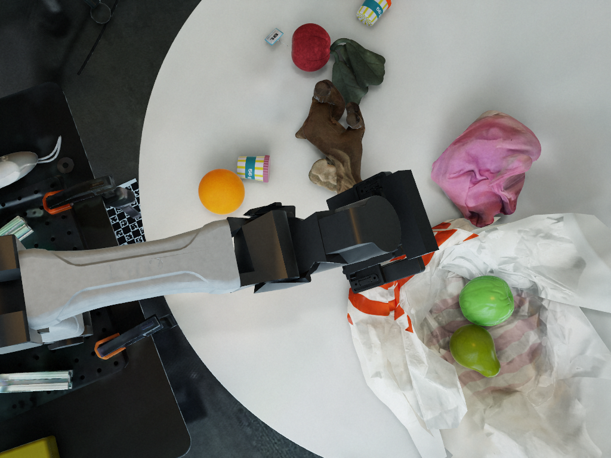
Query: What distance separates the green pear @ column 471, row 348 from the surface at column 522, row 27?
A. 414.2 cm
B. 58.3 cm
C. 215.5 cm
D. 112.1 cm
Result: B. 58.3 cm
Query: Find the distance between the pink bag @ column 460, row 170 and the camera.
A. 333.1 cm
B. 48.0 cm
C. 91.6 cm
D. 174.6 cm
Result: C. 91.6 cm
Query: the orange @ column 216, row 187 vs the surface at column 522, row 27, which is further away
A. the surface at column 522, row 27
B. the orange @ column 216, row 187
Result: A. the surface at column 522, row 27
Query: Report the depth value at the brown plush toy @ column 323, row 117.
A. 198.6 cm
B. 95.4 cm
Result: B. 95.4 cm
